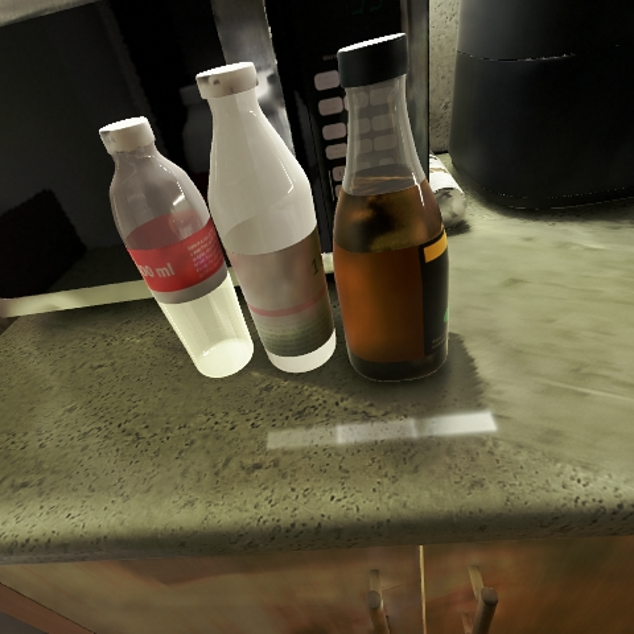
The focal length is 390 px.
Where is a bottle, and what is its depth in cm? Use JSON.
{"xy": [400, 242], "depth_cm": 22.2}
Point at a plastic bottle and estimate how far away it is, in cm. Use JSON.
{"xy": [289, 268], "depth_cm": 25.2}
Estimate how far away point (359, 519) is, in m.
0.220
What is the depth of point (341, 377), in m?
0.305
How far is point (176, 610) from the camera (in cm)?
41.7
